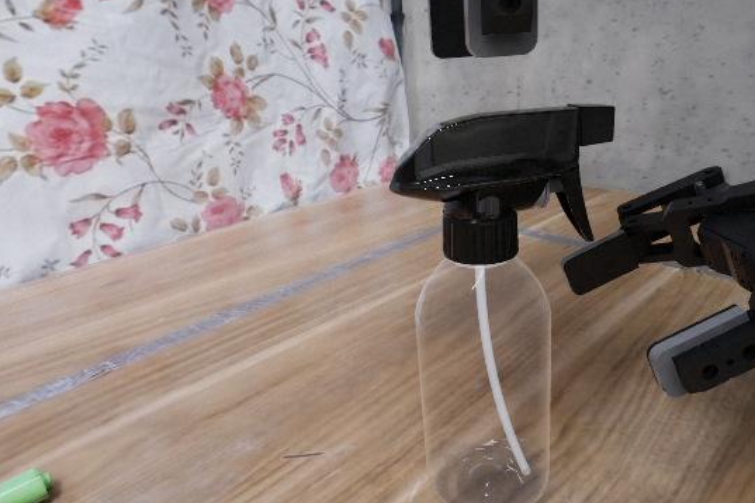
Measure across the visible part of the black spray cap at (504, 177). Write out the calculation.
Actual size ≈ 5.9 cm
Edge pixels: (498, 111), (512, 258)
Size in the image = √((512 − 498)² + (258 − 111)²) = 148 px
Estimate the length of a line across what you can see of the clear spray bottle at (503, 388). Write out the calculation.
Actual size ≈ 5.6 cm
Edge pixels: (420, 388), (549, 388)
Size in the image = 549 − 420 = 129 px
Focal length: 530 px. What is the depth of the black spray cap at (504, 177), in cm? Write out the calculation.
Depth = focal length × actual size / size in the image = 530 × 5.9 / 148 = 21.1 cm
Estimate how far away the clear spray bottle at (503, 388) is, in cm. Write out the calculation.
Depth = focal length × actual size / size in the image = 530 × 5.6 / 129 = 23.0 cm
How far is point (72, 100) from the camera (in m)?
0.58
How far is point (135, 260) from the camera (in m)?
0.62
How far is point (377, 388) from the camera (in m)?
0.35
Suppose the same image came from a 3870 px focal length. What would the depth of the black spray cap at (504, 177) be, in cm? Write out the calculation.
Depth = focal length × actual size / size in the image = 3870 × 5.9 / 148 = 154.3 cm
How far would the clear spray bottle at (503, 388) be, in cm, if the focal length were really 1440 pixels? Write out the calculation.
Depth = focal length × actual size / size in the image = 1440 × 5.6 / 129 = 62.5 cm
